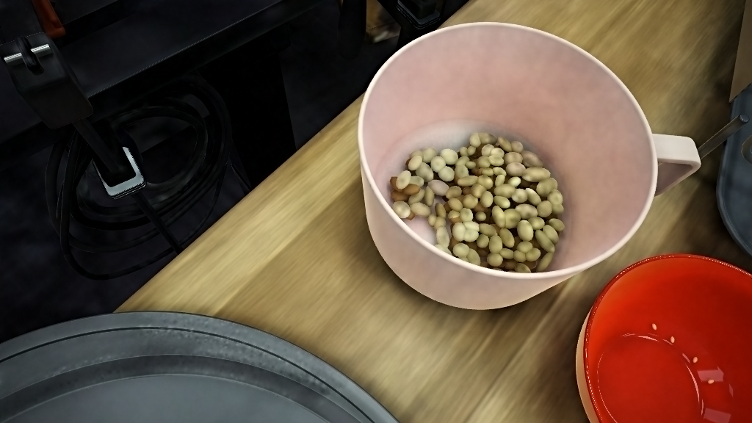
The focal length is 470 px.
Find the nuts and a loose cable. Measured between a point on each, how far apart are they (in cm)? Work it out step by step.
Nuts: at (480, 202), depth ≈ 27.0 cm
Loose cable: at (77, 171), depth ≈ 28.9 cm
Offset across the image ≈ 24.2 cm
Depth offset = 28.9 − 27.0 = 1.9 cm
Total distance = √(offset across the image² + depth offset²) = √(24.2² + 1.9²) = 24.3 cm
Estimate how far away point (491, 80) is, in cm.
25.6
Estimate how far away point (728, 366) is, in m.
0.24
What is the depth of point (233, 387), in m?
0.24
